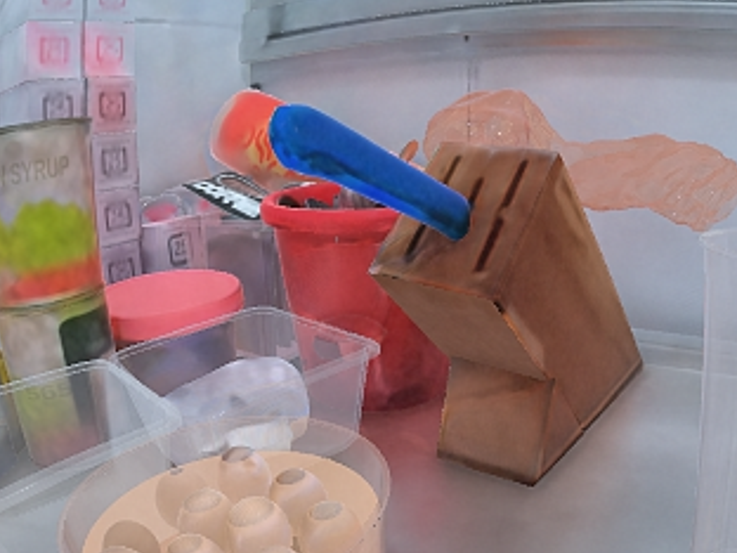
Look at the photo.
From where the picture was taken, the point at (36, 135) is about 0.331 meters away.
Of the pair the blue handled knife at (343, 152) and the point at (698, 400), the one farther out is the point at (698, 400).
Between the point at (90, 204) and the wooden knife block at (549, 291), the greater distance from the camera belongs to the point at (90, 204).
